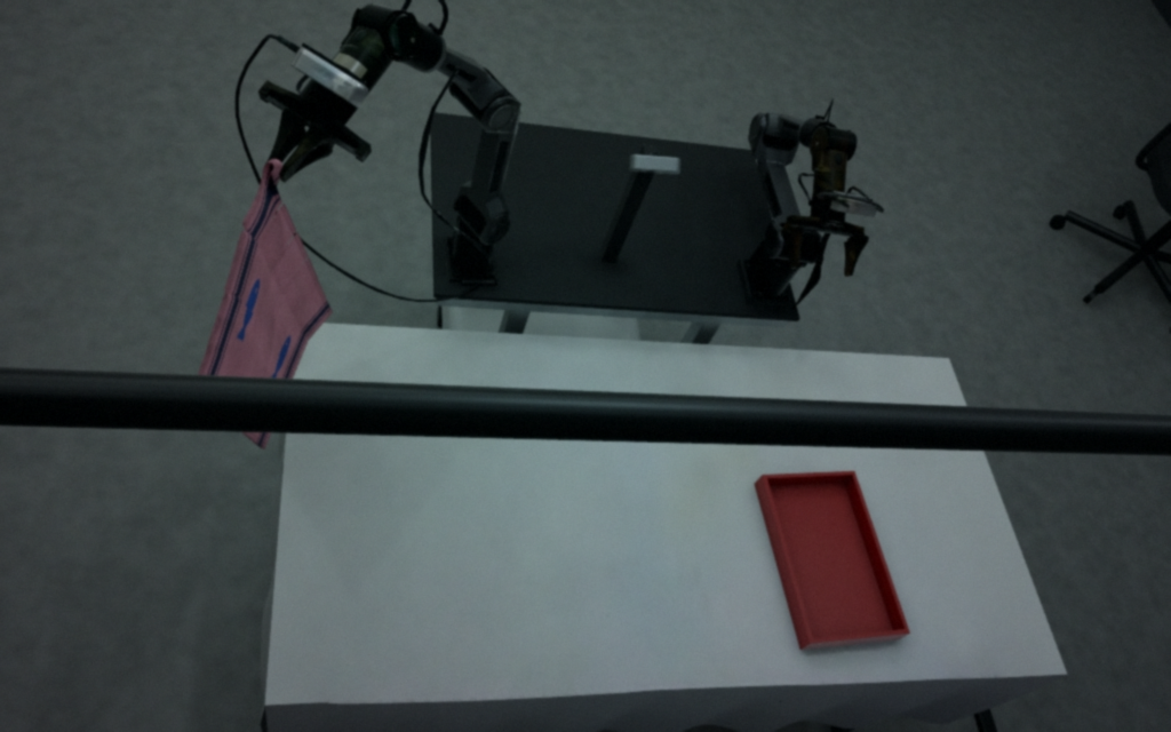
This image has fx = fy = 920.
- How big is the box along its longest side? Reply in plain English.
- 32 cm end to end.
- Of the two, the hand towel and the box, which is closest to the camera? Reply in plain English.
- the hand towel
